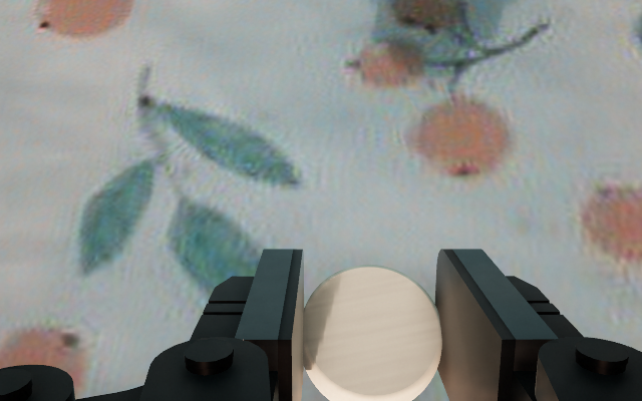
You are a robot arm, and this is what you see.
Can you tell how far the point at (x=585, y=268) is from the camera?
6.0 inches
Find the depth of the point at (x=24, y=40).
7.2 inches
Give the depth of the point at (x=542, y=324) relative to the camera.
2.9 inches
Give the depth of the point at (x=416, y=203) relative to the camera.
6.3 inches
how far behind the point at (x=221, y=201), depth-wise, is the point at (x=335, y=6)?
1.3 inches
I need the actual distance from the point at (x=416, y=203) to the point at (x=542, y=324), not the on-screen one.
3.4 inches
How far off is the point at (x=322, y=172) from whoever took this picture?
6.4 inches
